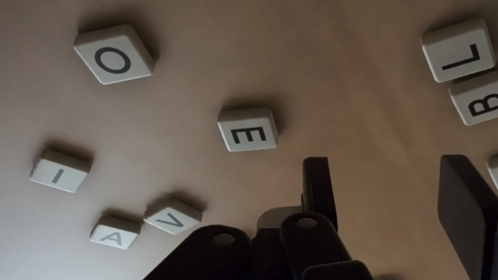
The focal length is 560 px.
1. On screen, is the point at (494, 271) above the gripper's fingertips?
No.
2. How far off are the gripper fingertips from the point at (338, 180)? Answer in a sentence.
Right now, the point at (338, 180) is 2.2 in from the gripper tips.
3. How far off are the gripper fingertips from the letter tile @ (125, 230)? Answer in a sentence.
Right now, the letter tile @ (125, 230) is 5.1 in from the gripper tips.
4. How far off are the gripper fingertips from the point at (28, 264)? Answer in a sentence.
Right now, the point at (28, 264) is 8.1 in from the gripper tips.
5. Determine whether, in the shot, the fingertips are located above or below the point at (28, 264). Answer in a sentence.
In the shot, the fingertips are above the point at (28, 264).
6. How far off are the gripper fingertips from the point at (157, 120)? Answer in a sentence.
Right now, the point at (157, 120) is 3.2 in from the gripper tips.
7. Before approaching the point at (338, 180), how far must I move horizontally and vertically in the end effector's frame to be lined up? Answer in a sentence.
To line the gripper up with the point at (338, 180) in its own frame, it should move 0.3 in to the left and 0.9 in down.
